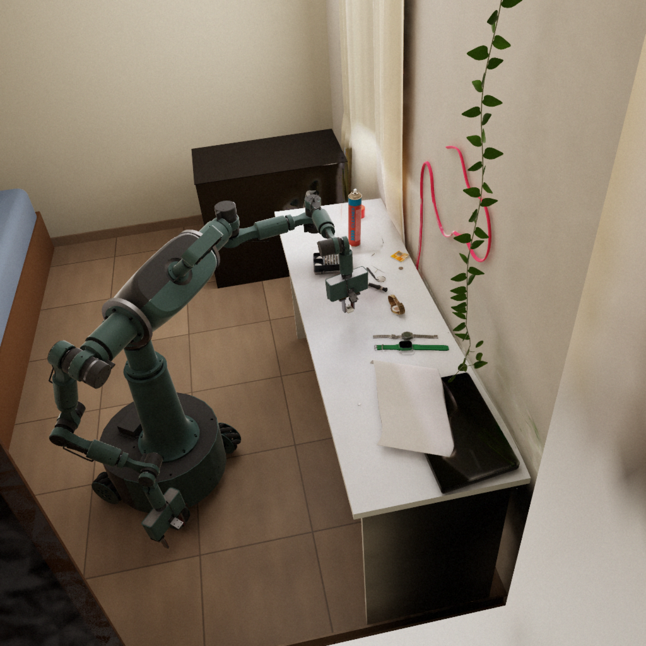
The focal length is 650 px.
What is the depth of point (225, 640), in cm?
229.8
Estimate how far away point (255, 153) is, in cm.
364.8
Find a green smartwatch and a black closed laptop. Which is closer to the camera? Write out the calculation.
Green smartwatch: at (400, 347), depth ~ 226.7 cm
Black closed laptop: at (488, 445), depth ~ 190.4 cm
Comparison: 190.4 < 226.7
Answer: black closed laptop
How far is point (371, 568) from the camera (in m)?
2.063
